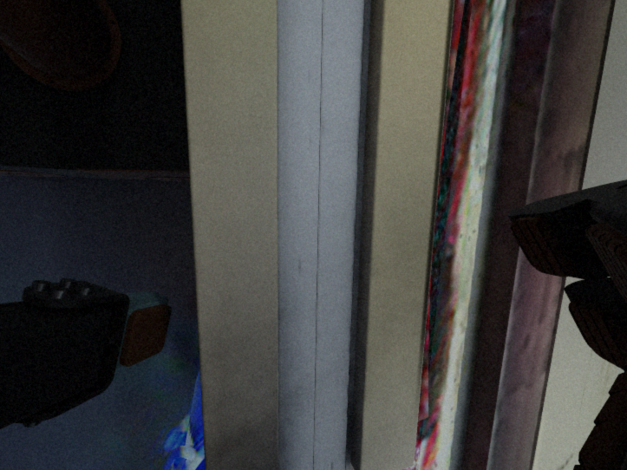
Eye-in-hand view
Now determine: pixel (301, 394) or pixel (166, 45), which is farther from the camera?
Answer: pixel (166, 45)
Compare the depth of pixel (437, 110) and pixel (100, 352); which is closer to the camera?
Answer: pixel (100, 352)
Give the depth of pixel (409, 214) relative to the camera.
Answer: 9.4 centimetres
